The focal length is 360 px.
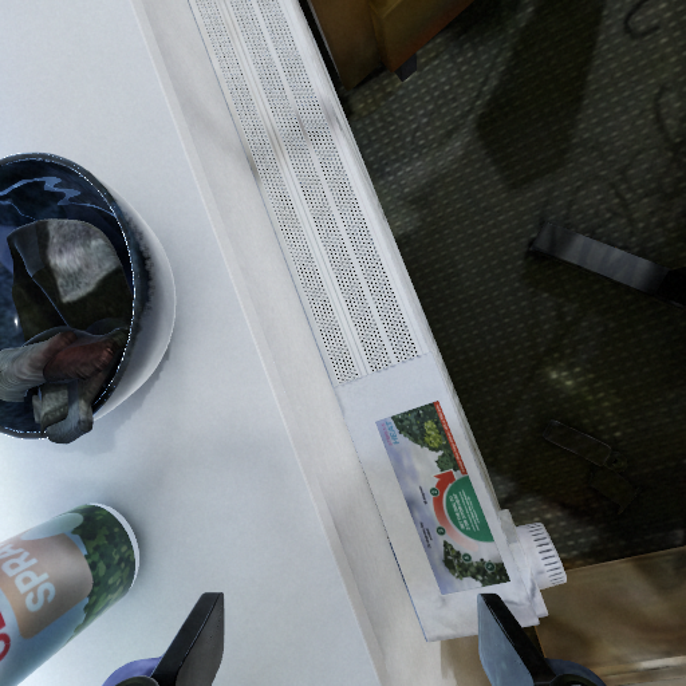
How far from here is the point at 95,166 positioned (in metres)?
0.304

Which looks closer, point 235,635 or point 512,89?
point 235,635

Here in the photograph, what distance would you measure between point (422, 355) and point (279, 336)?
16.0cm

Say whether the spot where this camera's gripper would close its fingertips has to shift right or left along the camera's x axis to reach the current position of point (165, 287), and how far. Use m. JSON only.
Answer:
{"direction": "left", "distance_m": 0.120}

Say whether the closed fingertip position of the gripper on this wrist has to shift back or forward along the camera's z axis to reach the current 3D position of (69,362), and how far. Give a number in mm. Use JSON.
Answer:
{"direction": "forward", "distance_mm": 78}

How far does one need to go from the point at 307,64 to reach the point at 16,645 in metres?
0.565

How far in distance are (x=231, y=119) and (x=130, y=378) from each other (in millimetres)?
376

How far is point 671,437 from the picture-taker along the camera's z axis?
0.861 m

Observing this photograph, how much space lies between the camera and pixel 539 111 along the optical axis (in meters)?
0.915

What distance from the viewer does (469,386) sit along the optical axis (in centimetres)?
97.4

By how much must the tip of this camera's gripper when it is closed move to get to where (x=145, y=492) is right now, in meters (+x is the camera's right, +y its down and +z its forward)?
(-0.164, 0.027, 0.162)

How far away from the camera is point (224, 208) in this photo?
0.338 metres

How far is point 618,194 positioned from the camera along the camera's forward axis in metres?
0.876

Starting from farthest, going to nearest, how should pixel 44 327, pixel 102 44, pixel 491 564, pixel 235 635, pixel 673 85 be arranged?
pixel 673 85, pixel 491 564, pixel 102 44, pixel 235 635, pixel 44 327

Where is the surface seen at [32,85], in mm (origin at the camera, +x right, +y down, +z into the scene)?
(-272, -226, 320)

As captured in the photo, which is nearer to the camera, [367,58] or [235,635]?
[235,635]

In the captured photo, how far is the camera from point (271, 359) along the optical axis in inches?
11.10

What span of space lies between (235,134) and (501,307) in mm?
759

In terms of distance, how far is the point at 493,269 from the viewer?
3.121ft

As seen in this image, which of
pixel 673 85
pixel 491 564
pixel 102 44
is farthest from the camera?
pixel 673 85

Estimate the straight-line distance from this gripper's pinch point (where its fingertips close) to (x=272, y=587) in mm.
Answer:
168

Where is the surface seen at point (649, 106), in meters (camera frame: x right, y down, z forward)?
(0.719, -0.555, 0.856)

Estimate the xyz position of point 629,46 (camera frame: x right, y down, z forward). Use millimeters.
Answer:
(677, -702, 863)

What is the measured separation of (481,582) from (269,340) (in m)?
0.342

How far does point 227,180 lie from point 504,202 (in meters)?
0.806

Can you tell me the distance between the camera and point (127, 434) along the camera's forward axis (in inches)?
11.84

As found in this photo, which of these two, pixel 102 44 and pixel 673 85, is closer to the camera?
pixel 102 44
